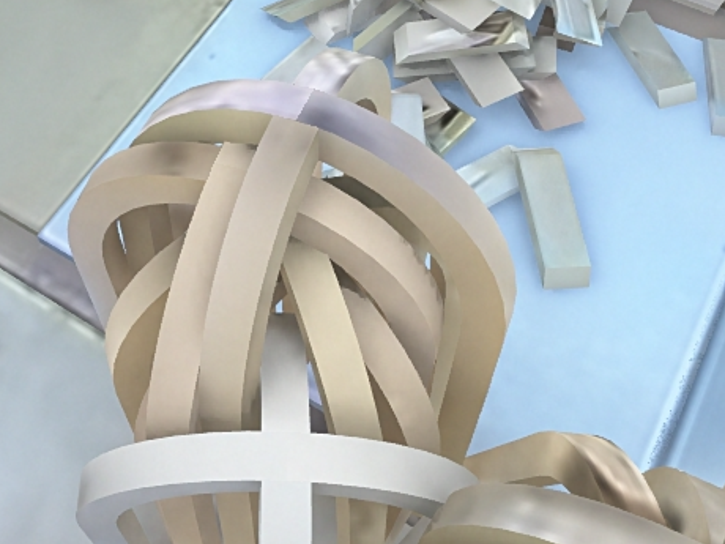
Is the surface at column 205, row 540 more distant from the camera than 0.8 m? No.
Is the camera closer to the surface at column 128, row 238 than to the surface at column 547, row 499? No.
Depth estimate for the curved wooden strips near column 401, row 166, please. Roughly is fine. 0.30 m.
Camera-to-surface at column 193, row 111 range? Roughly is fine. 0.31 m.
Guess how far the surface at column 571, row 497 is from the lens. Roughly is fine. 0.28 m.
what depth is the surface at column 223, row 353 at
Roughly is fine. 0.30 m.
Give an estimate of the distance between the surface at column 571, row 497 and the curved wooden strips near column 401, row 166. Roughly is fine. 0.11 m.
